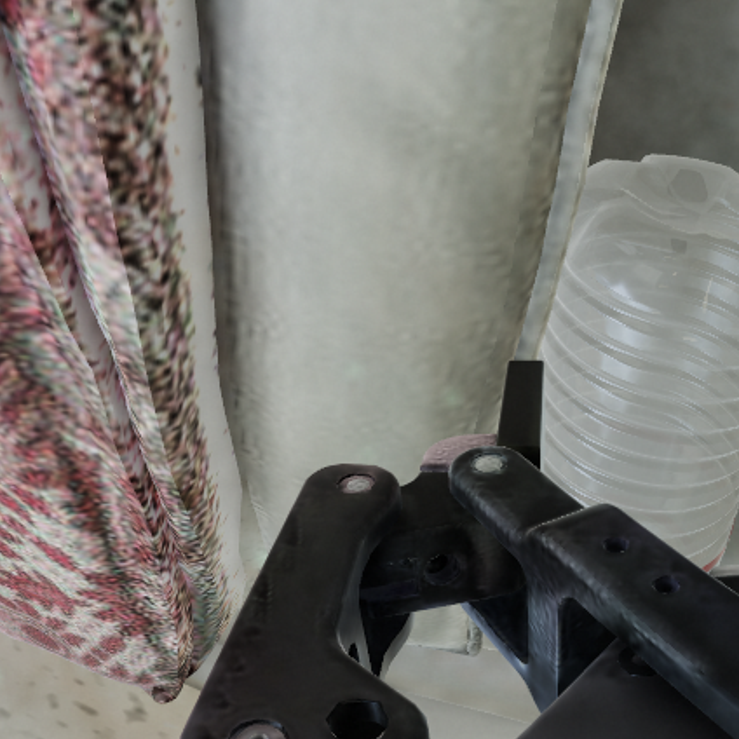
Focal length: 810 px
The z-distance from the camera to the spot at pixel (610, 589) is 3 inches.
The spot at pixel (495, 42) and the spot at pixel (103, 27) sit about 2 inches from each other.
The spot at pixel (495, 42) has a depth from the camera of 4 inches.
In the real scene, the spot at pixel (513, 616) and the spot at pixel (269, 239) are separated by 3 inches, point to point.
Comparing the spot at pixel (338, 661) with the spot at pixel (269, 239), the object at greater depth is the spot at pixel (269, 239).
The spot at pixel (258, 393) is at a depth of 7 inches.
